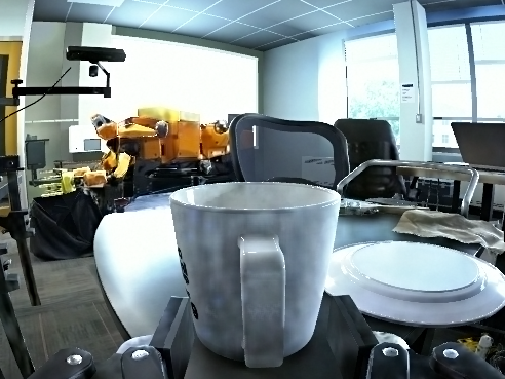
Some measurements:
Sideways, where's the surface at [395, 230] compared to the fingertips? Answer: Measured sideways from the fingers, the position of the surface at [395, 230] is 19.3 cm to the right.
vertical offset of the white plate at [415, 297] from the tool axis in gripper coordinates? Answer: The gripper's vertical error to the white plate at [415, 297], expressed in its own frame, is 3.5 cm down.
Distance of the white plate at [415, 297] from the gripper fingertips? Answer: Distance from the claw tips to the white plate at [415, 297] is estimated at 13.7 cm.
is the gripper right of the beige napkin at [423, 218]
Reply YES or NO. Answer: NO
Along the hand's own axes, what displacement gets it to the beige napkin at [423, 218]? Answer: In the tool frame, the offset from the fingertips to the beige napkin at [423, 218] is 24.9 cm to the right, 3.2 cm down and 28.8 cm forward.
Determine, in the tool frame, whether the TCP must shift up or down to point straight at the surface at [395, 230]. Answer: For pointing at the surface at [395, 230], the required vertical shift in the gripper frame is down.
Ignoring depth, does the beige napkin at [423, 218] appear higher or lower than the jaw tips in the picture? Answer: The beige napkin at [423, 218] is higher in the picture.
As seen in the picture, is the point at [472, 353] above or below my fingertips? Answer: In the picture, the point at [472, 353] is below the fingertips.
